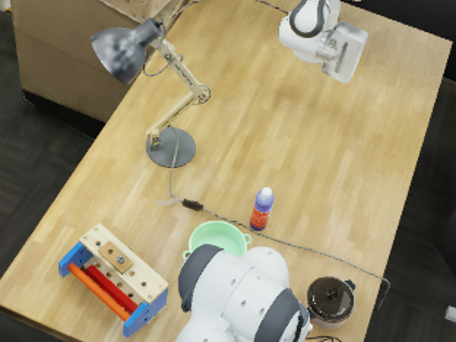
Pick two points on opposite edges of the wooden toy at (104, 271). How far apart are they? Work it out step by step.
Real size ≈ 26.7 cm
Opposite edges: (76, 244), (154, 317)
Apparent size = √((154 − 76)² + (317 − 244)²) = 107 px
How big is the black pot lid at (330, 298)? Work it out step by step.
Real size ≈ 12.1 cm
Opposite edges: (307, 298), (353, 298)
Apparent size = 353 − 307 = 46 px
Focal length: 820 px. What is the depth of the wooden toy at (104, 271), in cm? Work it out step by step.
Depth = focal length × real size / apparent size = 820 × 26.7 / 107 = 204.6 cm
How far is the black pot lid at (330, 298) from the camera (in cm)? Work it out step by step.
Depth = focal length × real size / apparent size = 820 × 12.1 / 46 = 215.7 cm
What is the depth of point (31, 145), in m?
3.303
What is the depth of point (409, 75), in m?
2.786
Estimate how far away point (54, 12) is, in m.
2.914
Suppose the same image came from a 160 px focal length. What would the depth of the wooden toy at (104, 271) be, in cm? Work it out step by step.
Depth = focal length × real size / apparent size = 160 × 26.7 / 107 = 39.9 cm
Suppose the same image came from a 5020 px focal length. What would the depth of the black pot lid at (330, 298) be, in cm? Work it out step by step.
Depth = focal length × real size / apparent size = 5020 × 12.1 / 46 = 1320.5 cm
